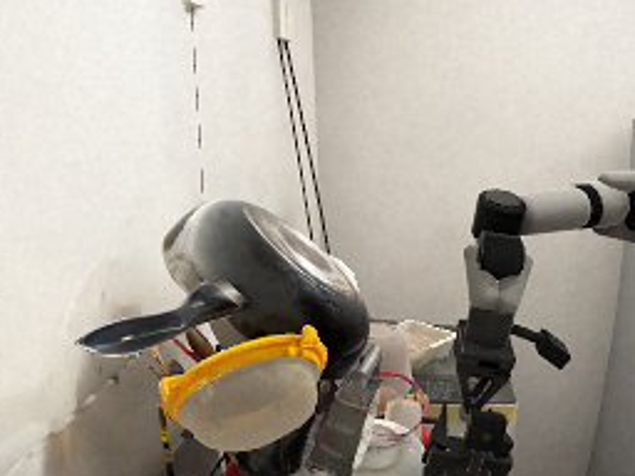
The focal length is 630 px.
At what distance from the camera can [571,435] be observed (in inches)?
88.06

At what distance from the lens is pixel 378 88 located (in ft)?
7.042

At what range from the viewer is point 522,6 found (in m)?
1.988

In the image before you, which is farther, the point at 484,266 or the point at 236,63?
the point at 236,63

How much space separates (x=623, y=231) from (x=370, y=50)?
1427 mm

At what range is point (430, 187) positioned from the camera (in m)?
2.179

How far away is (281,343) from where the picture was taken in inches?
23.50

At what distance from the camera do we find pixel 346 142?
220.8cm

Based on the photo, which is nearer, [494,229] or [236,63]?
[494,229]

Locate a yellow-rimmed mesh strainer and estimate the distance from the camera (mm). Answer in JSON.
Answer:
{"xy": [266, 397], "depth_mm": 577}

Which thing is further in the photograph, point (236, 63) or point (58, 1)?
point (236, 63)

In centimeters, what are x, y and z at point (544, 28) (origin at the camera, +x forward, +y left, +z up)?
(198.8, -76.1, 73.5)

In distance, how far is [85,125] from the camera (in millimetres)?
759

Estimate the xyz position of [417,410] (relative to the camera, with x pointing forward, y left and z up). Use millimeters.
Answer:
(970, -163, -271)

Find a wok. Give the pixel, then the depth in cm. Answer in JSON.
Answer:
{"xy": [214, 244], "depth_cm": 68.5}

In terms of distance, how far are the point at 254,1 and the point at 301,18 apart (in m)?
0.536

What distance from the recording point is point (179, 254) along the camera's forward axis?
703 mm

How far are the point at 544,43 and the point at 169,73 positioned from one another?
57.54 inches

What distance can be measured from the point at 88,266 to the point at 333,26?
5.288 ft
